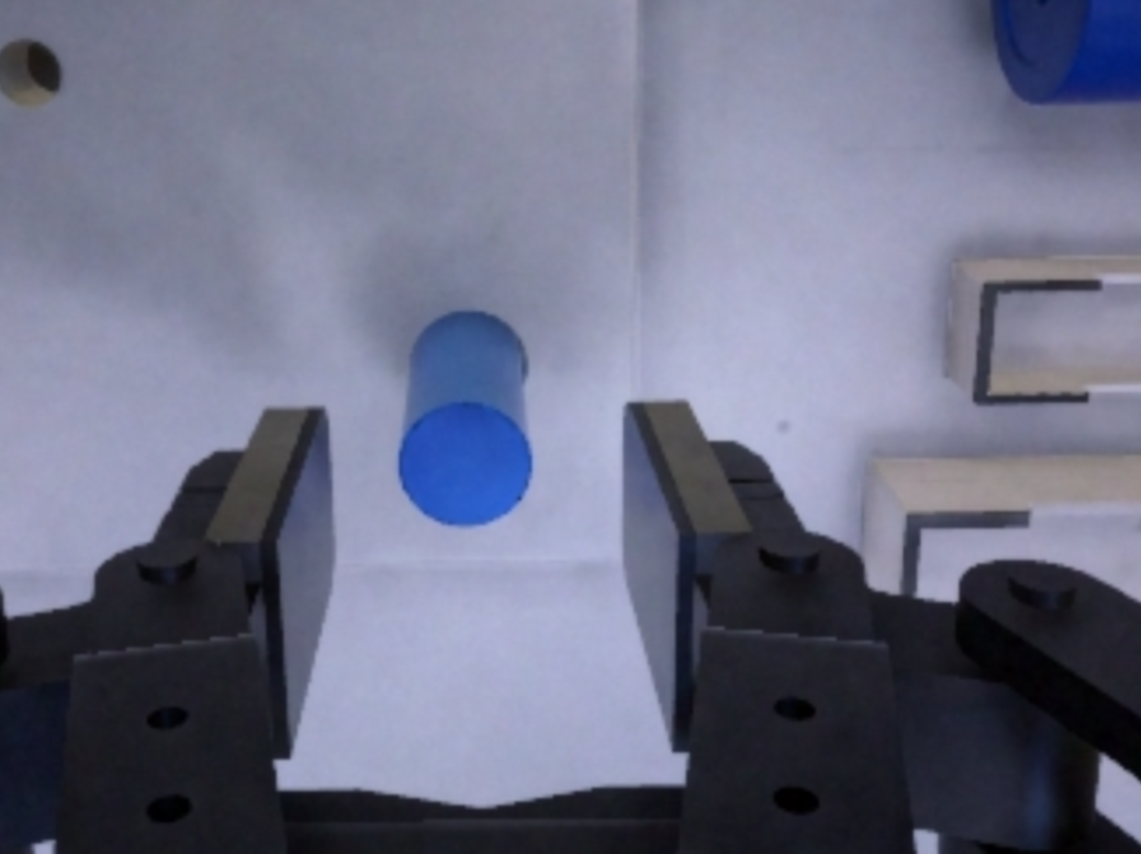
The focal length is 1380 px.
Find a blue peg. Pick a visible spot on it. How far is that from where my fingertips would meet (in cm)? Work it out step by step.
Where the fingertips would meet: at (477, 504), depth ≈ 15.3 cm
Blue peg: at (474, 362), depth ≈ 17.6 cm
Ahead = object depth - fingertip depth = 17.6 - 15.3 = 2.3 cm
Right of the fingertips ≈ 0.0 cm
Down from the fingertips ≈ -1.5 cm
Distance = √(ahead² + right² + down²) = √(2.3² + 0.0² + (-1.5)²) = 2.7 cm
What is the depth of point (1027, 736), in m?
0.104
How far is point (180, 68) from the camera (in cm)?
18.7
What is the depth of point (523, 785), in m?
0.233
